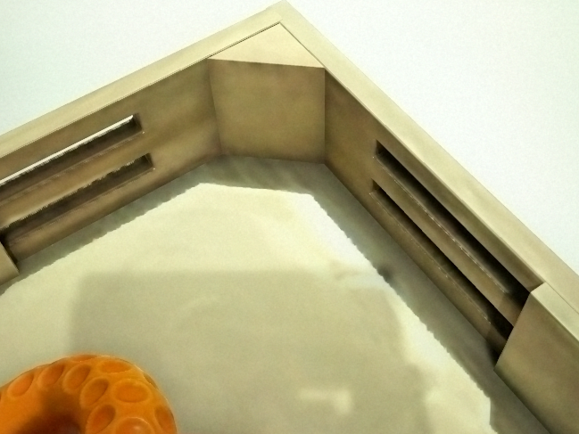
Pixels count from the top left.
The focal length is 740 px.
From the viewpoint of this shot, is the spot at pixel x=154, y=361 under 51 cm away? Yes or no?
yes

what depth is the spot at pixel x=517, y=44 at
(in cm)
32.1

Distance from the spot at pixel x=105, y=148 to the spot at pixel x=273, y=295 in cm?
7.6

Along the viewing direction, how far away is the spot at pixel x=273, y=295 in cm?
25.3

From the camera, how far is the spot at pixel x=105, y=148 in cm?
25.1

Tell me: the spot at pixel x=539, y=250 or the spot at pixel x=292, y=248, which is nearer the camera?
spot at pixel x=539, y=250

